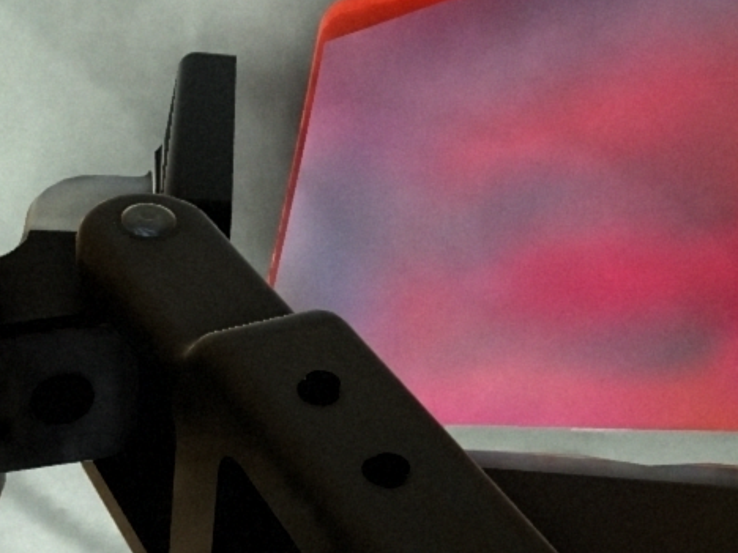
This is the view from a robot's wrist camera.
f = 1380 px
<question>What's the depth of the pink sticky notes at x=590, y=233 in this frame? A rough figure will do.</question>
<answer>16 centimetres</answer>
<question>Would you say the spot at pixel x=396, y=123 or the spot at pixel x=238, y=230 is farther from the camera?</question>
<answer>the spot at pixel x=238, y=230</answer>
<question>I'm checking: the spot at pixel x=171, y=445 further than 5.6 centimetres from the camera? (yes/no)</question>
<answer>yes</answer>
